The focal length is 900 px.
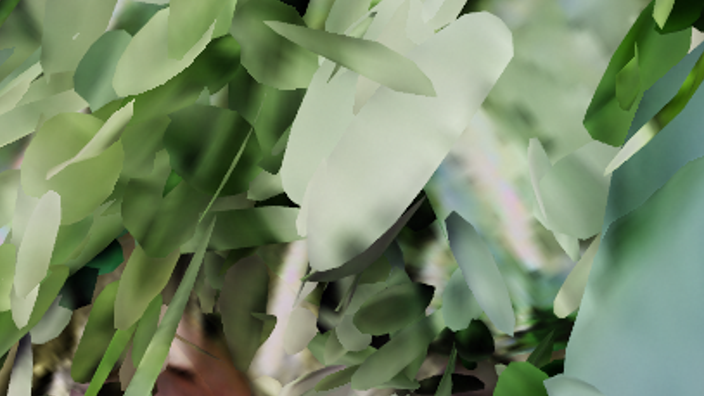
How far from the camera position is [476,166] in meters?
0.180

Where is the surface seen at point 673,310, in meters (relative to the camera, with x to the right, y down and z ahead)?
(0.046, 0.016, 0.130)

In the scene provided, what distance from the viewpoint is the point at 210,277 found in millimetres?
221

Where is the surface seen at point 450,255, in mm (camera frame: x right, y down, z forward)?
(22, 13, 198)

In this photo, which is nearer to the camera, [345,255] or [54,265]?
[345,255]

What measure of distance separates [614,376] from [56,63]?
13.2cm

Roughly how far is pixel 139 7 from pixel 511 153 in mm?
99

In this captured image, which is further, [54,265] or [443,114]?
[54,265]

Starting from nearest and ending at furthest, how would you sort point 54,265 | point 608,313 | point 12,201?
point 608,313
point 54,265
point 12,201

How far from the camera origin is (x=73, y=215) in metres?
0.146

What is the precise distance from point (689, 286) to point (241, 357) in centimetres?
12.2

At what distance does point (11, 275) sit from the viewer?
0.148 meters

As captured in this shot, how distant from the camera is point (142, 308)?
19.7cm

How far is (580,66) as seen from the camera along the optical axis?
169 millimetres

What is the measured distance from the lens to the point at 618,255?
0.130 meters

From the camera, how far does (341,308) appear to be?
17.3 centimetres

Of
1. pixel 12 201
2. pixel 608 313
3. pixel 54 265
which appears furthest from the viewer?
pixel 12 201

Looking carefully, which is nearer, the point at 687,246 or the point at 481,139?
the point at 687,246

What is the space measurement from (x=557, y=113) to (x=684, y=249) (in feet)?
0.155

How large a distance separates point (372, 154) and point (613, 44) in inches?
2.42

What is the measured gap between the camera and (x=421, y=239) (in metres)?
0.199

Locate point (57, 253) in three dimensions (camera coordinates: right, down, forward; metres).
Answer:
(-0.053, 0.010, 0.162)
